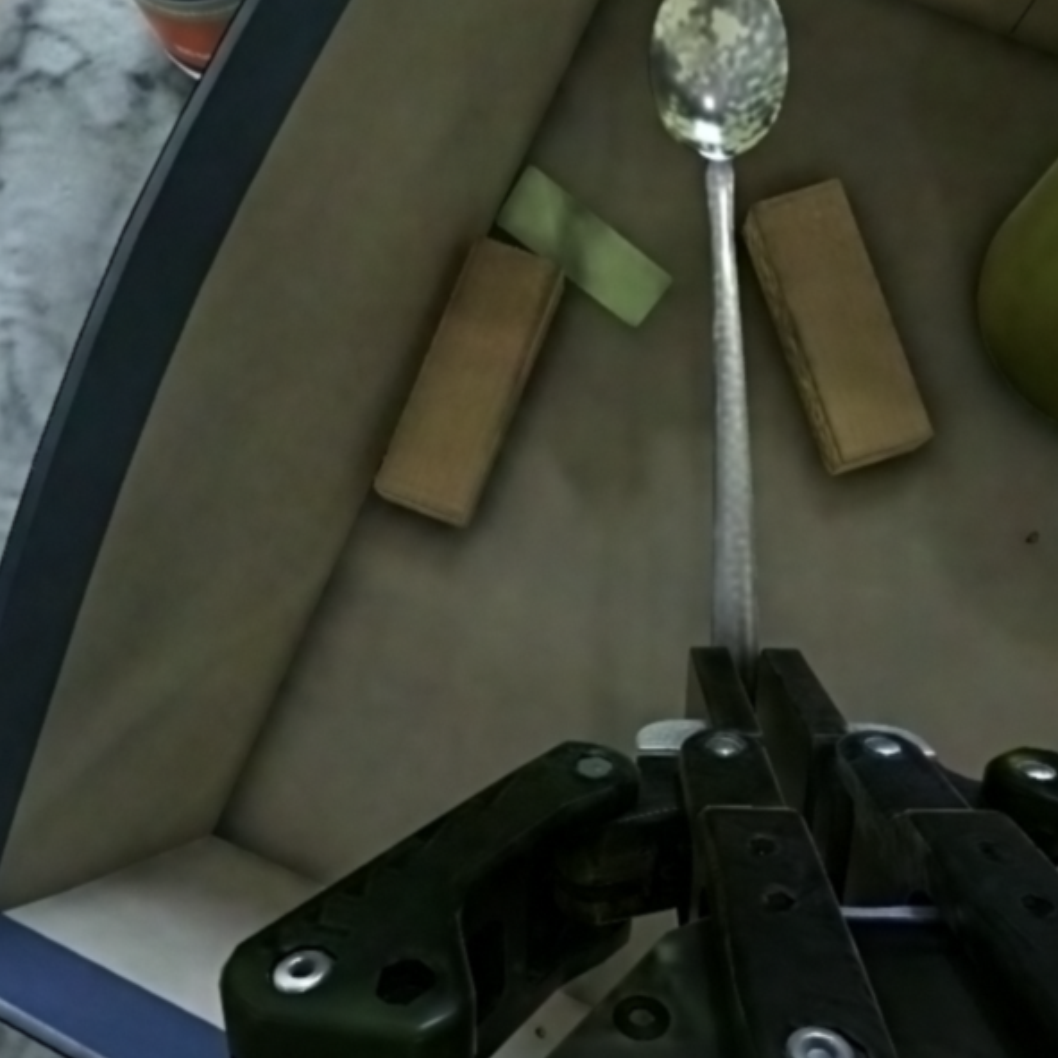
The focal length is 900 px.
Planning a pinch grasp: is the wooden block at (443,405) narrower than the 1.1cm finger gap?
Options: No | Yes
No
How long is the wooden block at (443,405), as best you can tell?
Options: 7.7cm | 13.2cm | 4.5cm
7.7cm
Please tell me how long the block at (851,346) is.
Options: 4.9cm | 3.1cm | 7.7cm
7.7cm
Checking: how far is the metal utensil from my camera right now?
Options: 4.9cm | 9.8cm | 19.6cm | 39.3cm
19.6cm
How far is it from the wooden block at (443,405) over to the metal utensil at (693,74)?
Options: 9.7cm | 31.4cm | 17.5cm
9.7cm
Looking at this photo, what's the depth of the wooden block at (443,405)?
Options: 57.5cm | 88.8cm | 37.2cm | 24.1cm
24.1cm
